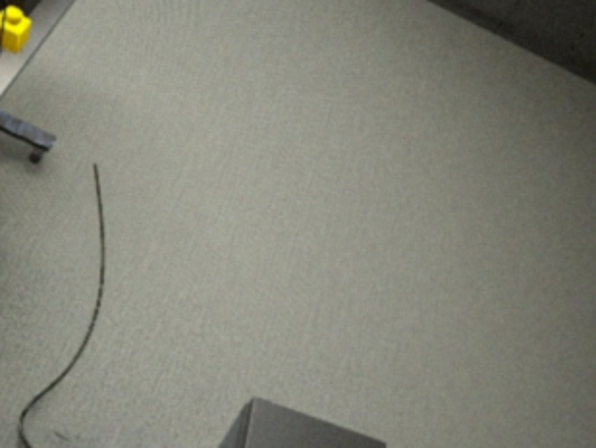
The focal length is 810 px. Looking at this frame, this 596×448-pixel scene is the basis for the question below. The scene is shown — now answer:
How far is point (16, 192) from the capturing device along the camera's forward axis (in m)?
2.657

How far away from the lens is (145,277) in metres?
2.651

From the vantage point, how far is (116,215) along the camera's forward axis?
2771 millimetres

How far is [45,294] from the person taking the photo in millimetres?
2447

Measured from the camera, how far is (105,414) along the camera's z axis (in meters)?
2.269

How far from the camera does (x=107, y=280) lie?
2576mm

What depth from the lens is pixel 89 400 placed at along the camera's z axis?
7.469 ft

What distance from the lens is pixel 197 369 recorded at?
2.500 metres
